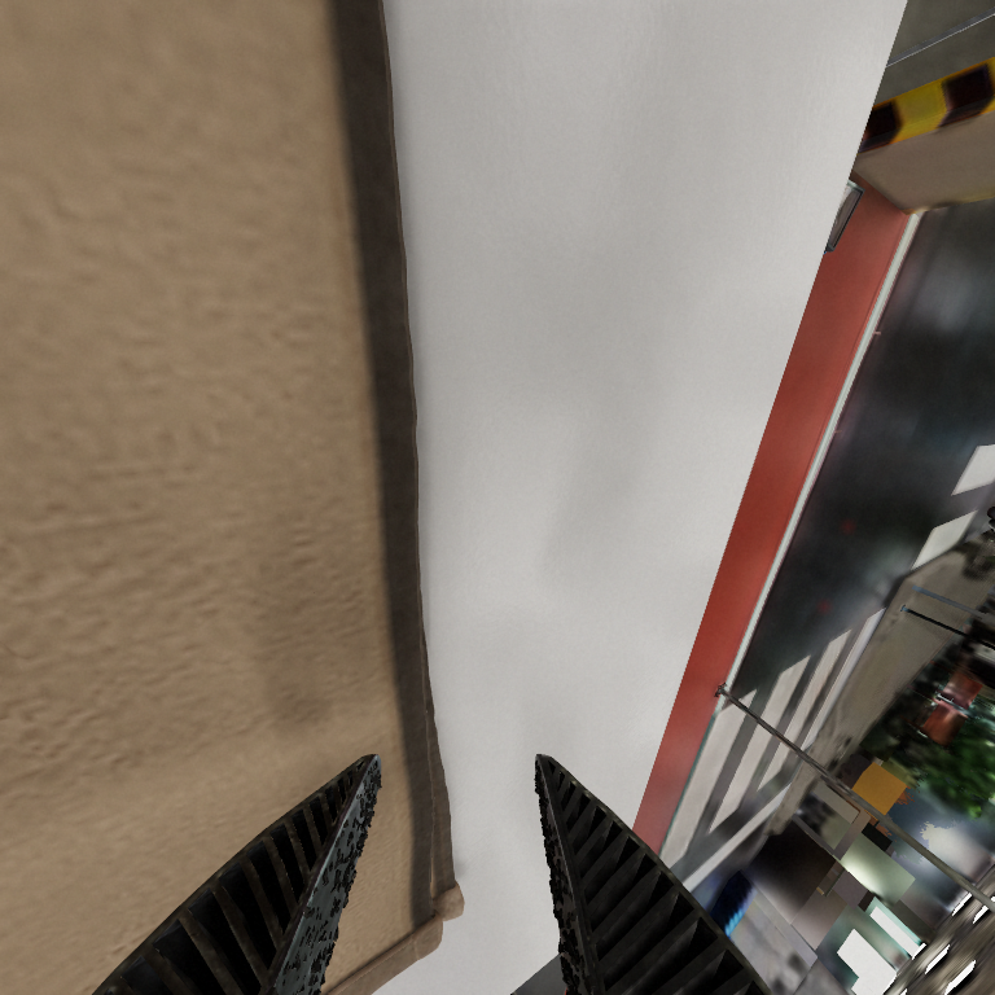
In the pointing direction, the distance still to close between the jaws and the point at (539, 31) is 5 cm.
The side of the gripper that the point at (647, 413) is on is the right.
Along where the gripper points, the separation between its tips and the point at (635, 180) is 6 cm.
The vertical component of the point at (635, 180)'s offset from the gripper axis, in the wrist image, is 15 cm up.
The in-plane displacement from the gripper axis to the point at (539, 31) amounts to 2 cm to the right and 17 cm up.
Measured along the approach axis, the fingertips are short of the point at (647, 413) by 7 cm.
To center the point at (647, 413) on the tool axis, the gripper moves 7 cm to the right and 8 cm up.
